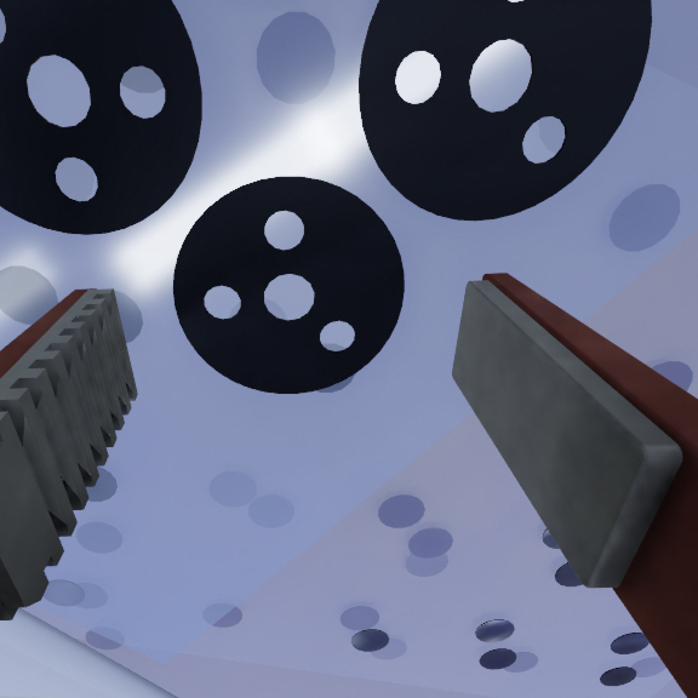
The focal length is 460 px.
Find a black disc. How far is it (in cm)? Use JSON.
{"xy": [258, 296], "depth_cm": 9.2}
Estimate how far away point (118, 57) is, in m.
0.072
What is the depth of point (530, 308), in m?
0.061
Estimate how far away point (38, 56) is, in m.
0.072
